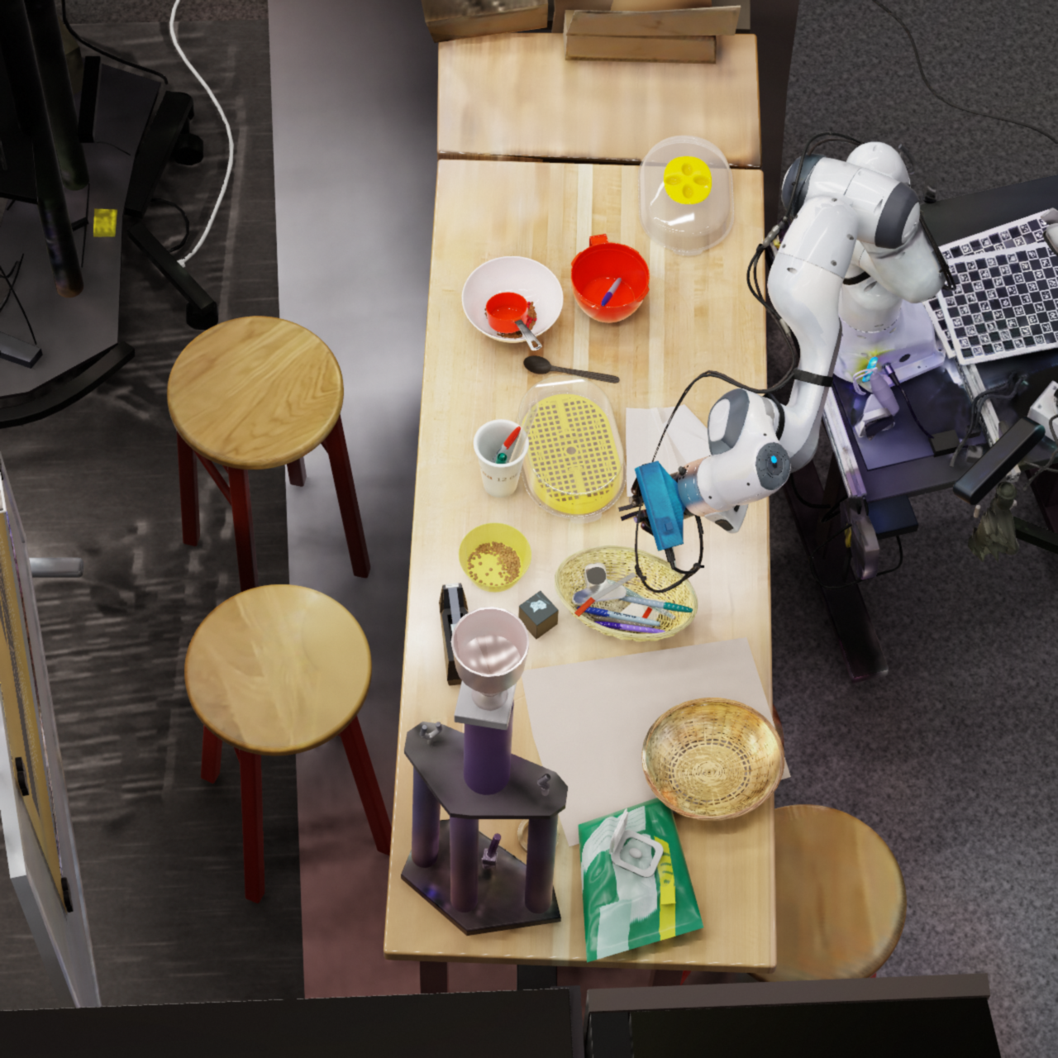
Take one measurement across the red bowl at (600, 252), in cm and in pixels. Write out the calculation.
Physical span ≈ 14.4 cm
Edge pixels: (574, 257), (641, 302)
Span in the image = √((641 − 574)² + (302 − 257)²) = 81 px
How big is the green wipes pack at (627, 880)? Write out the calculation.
Physical span ≈ 21.7 cm
Edge pixels: (610, 813), (645, 944)
Span in the image = √((645 − 610)² + (944 − 813)²) = 136 px
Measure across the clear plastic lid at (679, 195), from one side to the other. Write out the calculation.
Physical span ≈ 17.1 cm
Edge pixels: (638, 195), (733, 195)
Span in the image = 733 − 638 = 95 px
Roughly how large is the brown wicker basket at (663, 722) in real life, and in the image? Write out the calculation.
Physical span ≈ 22.6 cm
Edge pixels: (641, 759), (784, 759)
Span in the image = 784 − 641 = 143 px
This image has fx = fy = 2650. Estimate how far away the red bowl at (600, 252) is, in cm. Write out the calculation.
Distance = focal length × physical span / span in the image = 2650 × 14.4 / 81 = 471.1 cm
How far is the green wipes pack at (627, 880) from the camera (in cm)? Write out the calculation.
Distance = focal length × physical span / span in the image = 2650 × 21.7 / 136 = 422.8 cm
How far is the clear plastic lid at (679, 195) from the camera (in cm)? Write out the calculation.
Distance = focal length × physical span / span in the image = 2650 × 17.1 / 95 = 477.0 cm
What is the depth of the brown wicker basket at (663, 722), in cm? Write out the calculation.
Distance = focal length × physical span / span in the image = 2650 × 22.6 / 143 = 418.8 cm
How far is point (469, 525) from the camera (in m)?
4.437
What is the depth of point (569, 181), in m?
4.788
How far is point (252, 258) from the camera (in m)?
5.862
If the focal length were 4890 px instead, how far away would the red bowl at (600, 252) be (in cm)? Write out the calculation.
Distance = focal length × physical span / span in the image = 4890 × 14.4 / 81 = 869.3 cm
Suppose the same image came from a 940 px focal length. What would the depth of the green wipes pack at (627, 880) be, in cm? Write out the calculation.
Distance = focal length × physical span / span in the image = 940 × 21.7 / 136 = 150.0 cm
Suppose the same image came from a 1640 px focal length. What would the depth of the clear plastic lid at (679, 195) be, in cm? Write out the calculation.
Distance = focal length × physical span / span in the image = 1640 × 17.1 / 95 = 295.2 cm
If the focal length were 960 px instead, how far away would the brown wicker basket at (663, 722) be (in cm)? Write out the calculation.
Distance = focal length × physical span / span in the image = 960 × 22.6 / 143 = 151.7 cm
